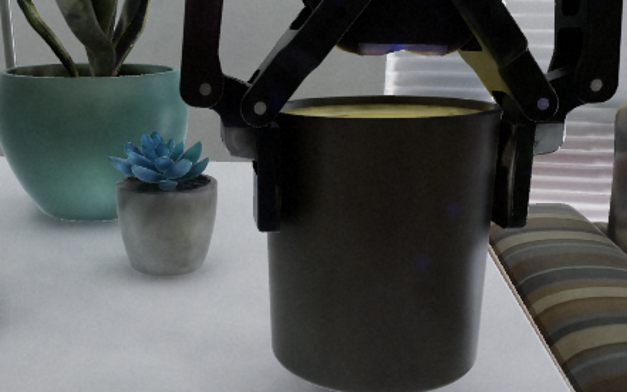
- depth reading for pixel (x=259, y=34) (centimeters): 112.2
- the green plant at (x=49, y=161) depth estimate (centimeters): 52.2
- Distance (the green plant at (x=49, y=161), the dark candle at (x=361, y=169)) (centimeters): 32.4
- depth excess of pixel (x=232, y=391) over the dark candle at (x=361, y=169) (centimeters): 6.2
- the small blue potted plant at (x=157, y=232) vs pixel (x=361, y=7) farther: small blue potted plant at (x=157, y=232)
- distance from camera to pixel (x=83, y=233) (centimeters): 53.2
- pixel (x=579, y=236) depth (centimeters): 70.6
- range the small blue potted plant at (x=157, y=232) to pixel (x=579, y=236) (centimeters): 41.6
